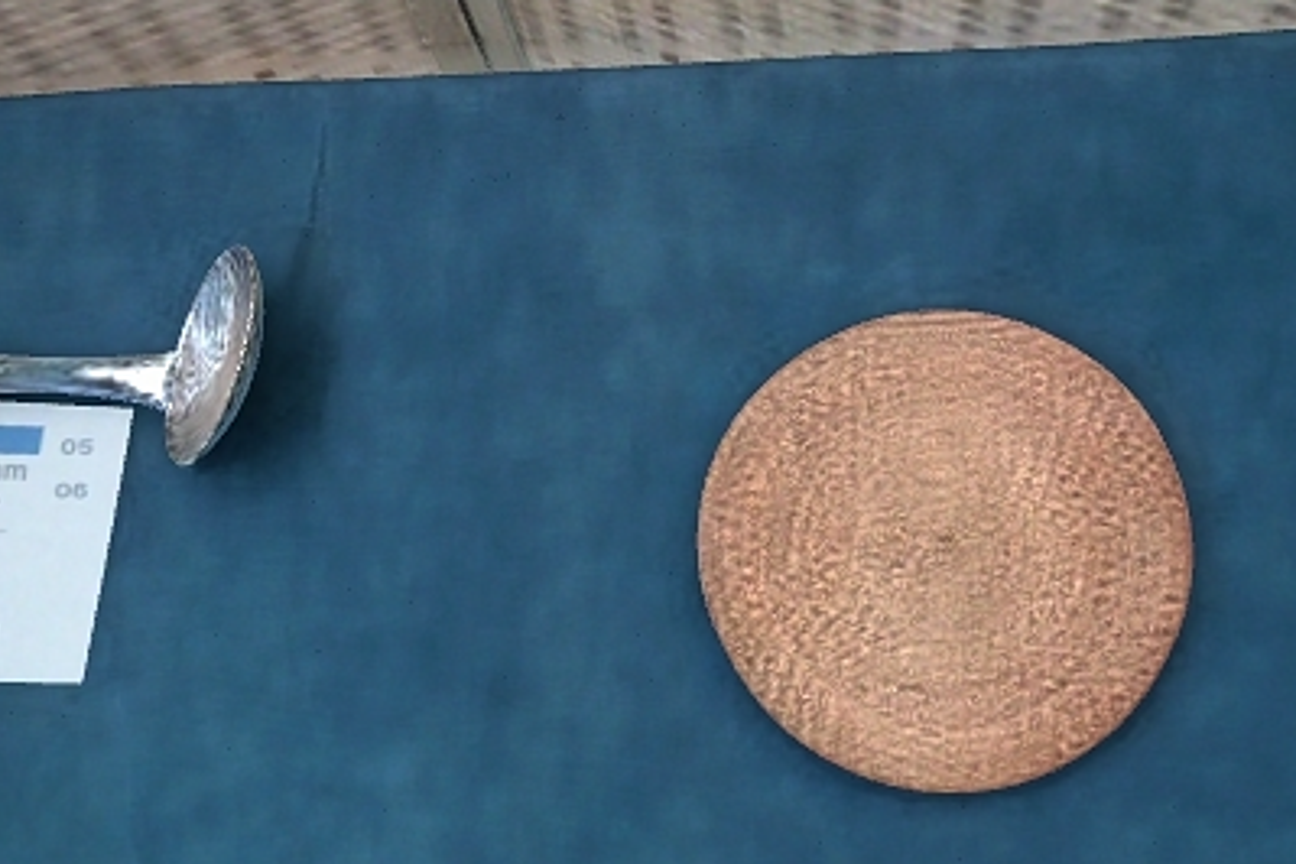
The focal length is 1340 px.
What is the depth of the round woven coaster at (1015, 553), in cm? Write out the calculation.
Physical span ≈ 15.4 cm
Edge pixels: (698, 552), (1191, 552)
Span in pixels = 1191 − 698 = 493 px
Depth = focal length × physical span ÷ span in pixels = 1340 × 15.4 ÷ 493 = 41.9 cm
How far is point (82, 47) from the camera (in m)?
0.724
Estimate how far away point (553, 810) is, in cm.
40.5
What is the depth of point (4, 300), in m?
0.466
